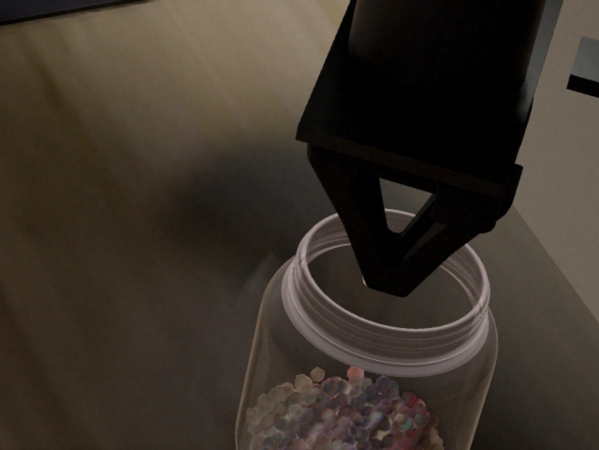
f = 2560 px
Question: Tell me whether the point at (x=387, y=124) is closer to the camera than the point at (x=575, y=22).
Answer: yes

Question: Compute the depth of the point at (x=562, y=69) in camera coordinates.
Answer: 2.329 m

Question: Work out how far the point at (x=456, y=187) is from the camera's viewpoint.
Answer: 0.787 m

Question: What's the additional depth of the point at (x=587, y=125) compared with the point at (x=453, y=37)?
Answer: 1.509 m

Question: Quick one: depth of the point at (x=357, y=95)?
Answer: 0.790 m

